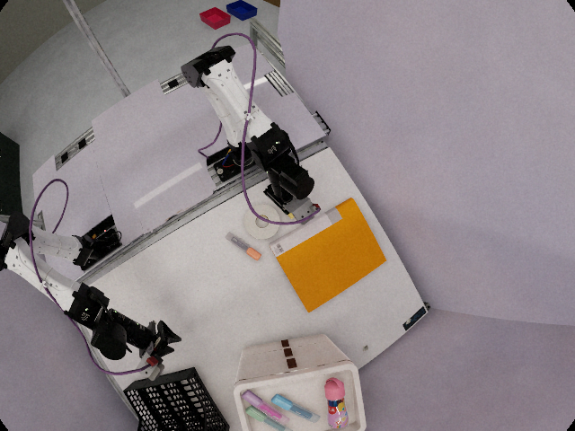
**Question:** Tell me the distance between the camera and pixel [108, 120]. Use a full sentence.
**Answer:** From the viewpoint of this photo, pixel [108, 120] is 75.5 centimeters away.

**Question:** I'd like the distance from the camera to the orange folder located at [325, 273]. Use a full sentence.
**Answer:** The distance between the camera and the orange folder located at [325, 273] comes out to 72.3 centimeters.

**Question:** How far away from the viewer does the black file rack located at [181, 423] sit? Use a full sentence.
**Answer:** Measured from the camera, the black file rack located at [181, 423] is 47.0 centimeters away.

